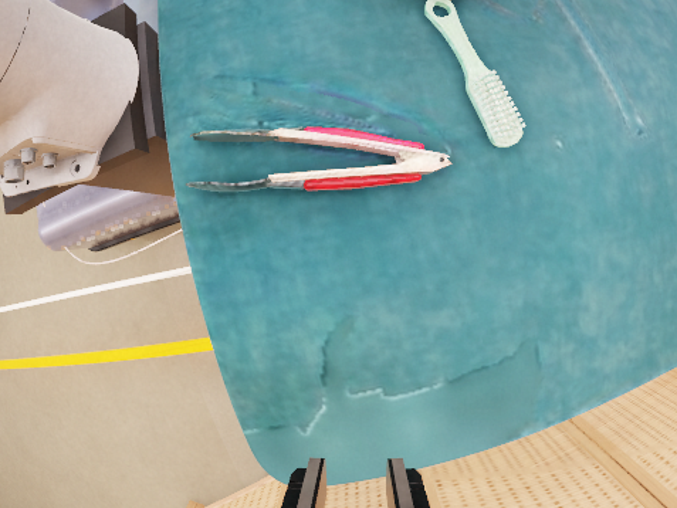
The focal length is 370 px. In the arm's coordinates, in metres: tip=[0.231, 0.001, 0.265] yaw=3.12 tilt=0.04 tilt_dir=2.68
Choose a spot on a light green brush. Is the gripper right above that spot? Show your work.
Light green brush: at (497, 131)
Going straight down, the gripper lands at: (351, 348)
Gap right in the image ≈ 0.126 m
Gap up in the image ≈ 0.193 m
Image right, in the arm's axes = (cos(yaw), sin(yaw)) = (cos(3.12), sin(3.12)) = (-1.000, 0.022)
Image up, in the arm's axes = (-sin(yaw), cos(yaw)) = (-0.022, -1.000)
Move = gap right × image right + gap up × image up = 0.126 × (-1.000, 0.022) + 0.193 × (-0.022, -1.000) = (-0.130, -0.190) m
Goal = tip + move = (0.231, 0.001) + (-0.130, -0.190) = (0.101, -0.189) m
Length of the move = √((-0.130)² + (-0.190)²) = 0.230 m
Lined up (within 0.02 m)? 0.230 ≥ 0.02, so no
